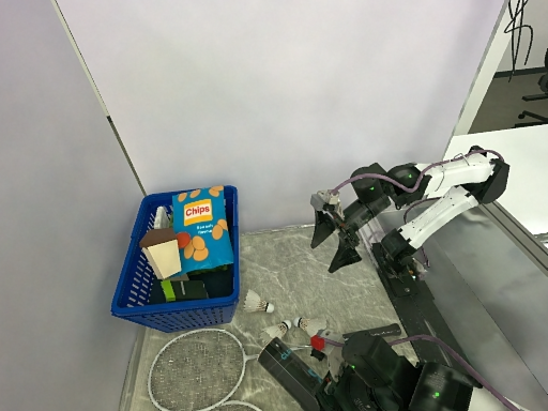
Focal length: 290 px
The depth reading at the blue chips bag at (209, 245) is 729 millimeters.
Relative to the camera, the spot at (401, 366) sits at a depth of 412 millimeters.
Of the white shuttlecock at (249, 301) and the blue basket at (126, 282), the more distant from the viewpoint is the white shuttlecock.
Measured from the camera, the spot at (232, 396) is 694 millimeters away.
